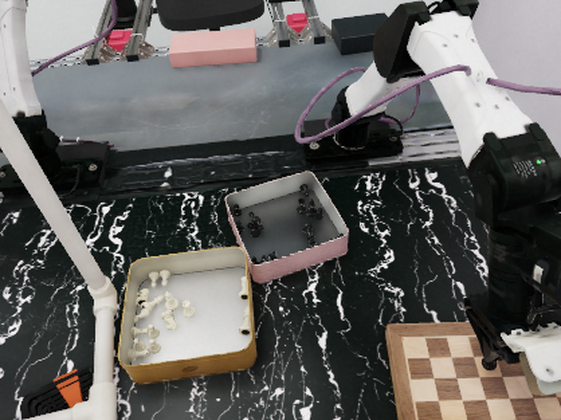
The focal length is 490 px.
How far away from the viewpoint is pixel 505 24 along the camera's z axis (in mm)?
920

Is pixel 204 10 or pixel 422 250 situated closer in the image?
pixel 422 250

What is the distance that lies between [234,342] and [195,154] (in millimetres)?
451

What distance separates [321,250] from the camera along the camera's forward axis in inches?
31.02

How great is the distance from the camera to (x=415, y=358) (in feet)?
2.173

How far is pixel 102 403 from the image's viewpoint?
642 millimetres

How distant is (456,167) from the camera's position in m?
0.953

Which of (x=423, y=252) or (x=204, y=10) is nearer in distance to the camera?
(x=423, y=252)

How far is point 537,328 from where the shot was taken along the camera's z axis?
19.04 inches

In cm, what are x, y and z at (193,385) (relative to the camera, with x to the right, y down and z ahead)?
(-12.1, 24.6, 68.6)

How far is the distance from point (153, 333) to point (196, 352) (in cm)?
7.2

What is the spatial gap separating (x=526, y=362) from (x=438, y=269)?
33.3cm

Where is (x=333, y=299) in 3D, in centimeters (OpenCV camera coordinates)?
(8.4, 14.2, 76.5)

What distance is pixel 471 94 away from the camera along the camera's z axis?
50.3 centimetres

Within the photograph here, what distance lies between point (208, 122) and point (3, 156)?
44.1 cm

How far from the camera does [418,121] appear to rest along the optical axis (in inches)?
41.77

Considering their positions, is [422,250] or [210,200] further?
[210,200]
